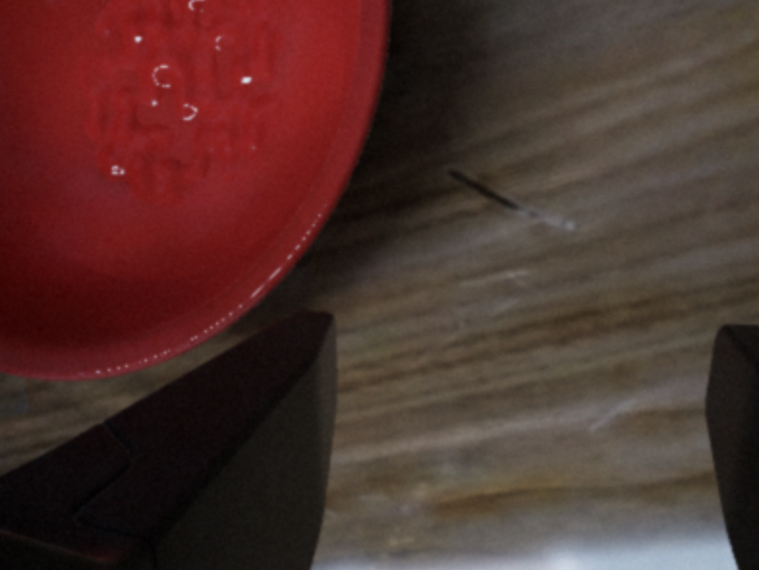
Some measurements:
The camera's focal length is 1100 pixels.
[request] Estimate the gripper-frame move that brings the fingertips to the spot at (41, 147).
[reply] left: 5.0 inches, down: 1.6 inches, forward: 8.2 inches
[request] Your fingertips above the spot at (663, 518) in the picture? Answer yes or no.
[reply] yes
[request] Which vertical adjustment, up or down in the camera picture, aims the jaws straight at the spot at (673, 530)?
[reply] down
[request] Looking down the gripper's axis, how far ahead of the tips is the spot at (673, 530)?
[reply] 4.7 inches
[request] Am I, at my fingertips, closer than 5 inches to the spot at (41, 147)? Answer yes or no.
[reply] no
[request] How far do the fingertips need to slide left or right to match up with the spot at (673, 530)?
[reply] right: 1.8 inches
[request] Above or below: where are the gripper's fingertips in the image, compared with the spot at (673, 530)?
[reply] above
